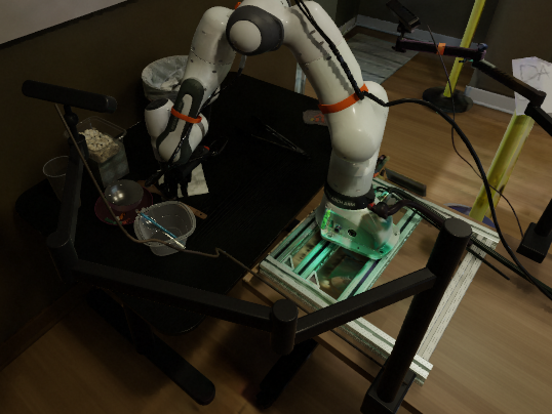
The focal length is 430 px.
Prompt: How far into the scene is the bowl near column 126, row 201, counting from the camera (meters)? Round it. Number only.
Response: 1.4

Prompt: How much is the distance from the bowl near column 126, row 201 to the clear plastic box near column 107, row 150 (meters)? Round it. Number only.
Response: 0.2

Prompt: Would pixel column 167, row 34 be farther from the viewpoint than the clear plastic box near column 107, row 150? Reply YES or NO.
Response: YES.

